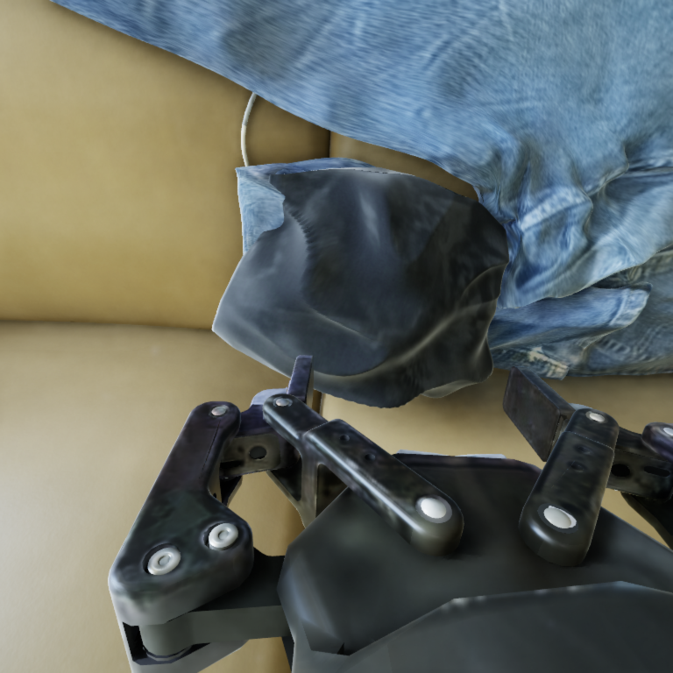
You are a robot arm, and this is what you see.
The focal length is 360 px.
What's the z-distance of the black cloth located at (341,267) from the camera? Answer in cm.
23.5 centimeters.
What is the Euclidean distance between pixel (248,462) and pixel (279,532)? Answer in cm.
18.6 centimeters.
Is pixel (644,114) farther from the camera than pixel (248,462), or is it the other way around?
Pixel (644,114).
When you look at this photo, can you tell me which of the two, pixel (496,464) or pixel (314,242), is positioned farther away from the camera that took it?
Pixel (314,242).
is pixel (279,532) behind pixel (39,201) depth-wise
No.
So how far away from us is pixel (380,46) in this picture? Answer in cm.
23.2 centimeters.
